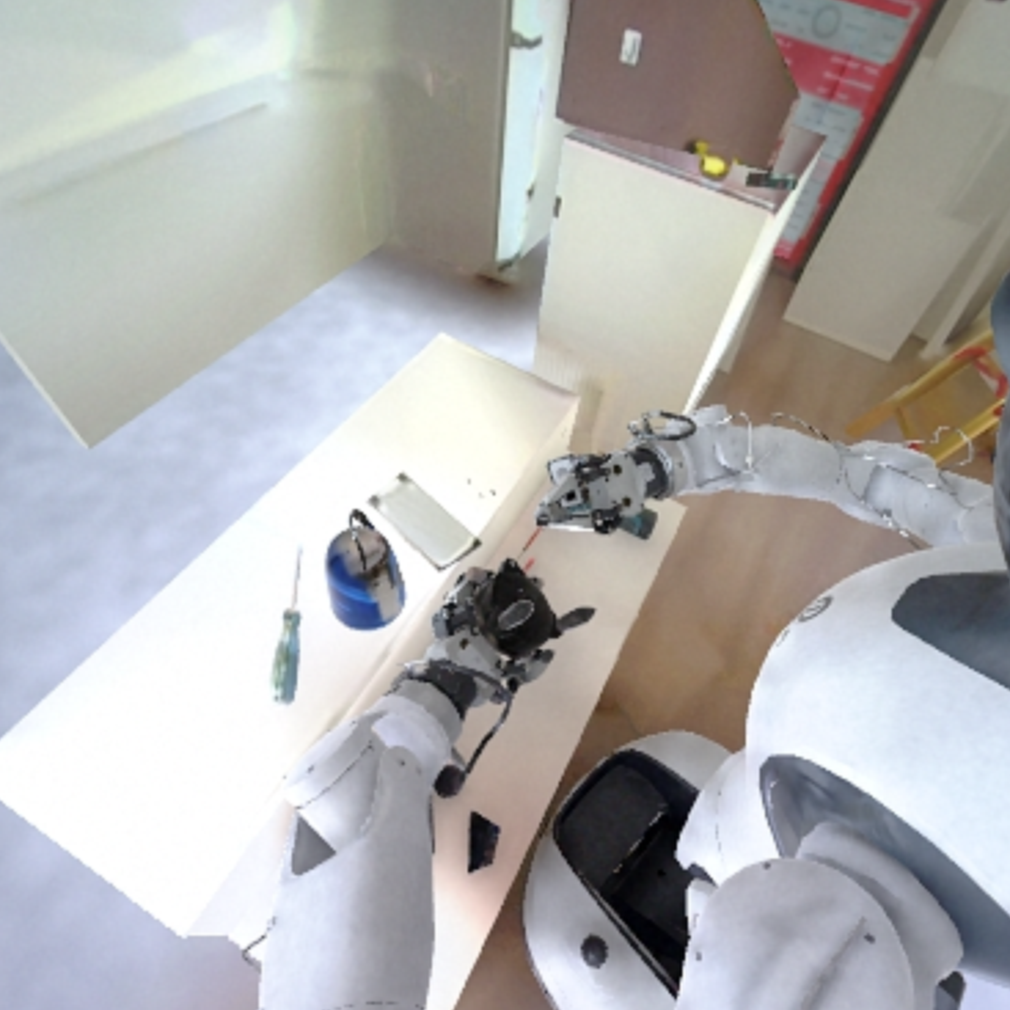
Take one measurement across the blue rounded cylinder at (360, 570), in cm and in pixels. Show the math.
Physical size ≈ 8.4 cm
Edges: (325, 577), (398, 563)
Size in the image = √((398 - 325)² + (577 - 563)²) = 74 px
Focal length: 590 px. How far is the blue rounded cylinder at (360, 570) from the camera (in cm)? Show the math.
Depth = focal length · physical size / size in the image = 590 · 8.4 / 74 = 67.0 cm
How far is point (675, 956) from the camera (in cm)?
117.0
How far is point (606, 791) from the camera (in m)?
1.341
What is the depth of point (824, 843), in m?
0.377
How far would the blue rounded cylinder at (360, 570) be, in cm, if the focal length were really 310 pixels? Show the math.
Depth = focal length · physical size / size in the image = 310 · 8.4 / 74 = 35.2 cm
